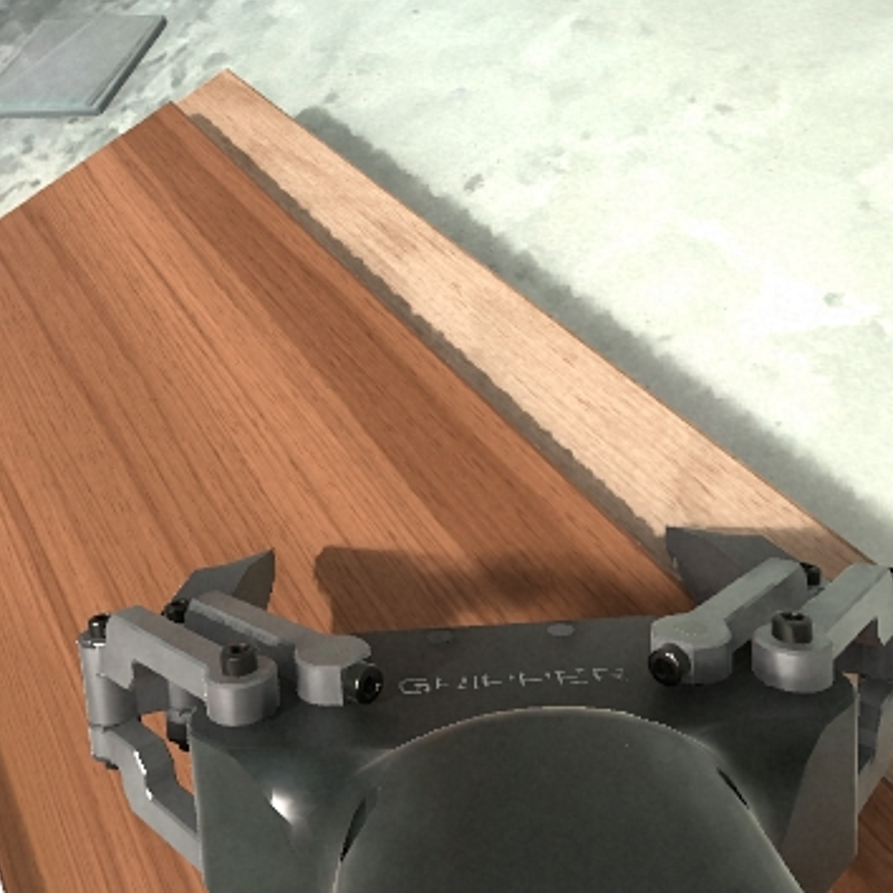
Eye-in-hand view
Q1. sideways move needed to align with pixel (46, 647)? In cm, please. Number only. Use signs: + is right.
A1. -12.4

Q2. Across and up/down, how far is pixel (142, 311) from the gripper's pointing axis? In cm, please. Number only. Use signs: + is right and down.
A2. [-11.9, -5.9]

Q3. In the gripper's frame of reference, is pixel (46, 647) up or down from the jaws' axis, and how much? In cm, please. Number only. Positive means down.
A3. 3.9

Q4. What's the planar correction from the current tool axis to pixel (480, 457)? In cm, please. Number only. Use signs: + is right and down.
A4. [0.5, -1.9]

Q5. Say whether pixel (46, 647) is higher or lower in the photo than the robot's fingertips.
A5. lower

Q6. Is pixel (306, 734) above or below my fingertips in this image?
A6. below

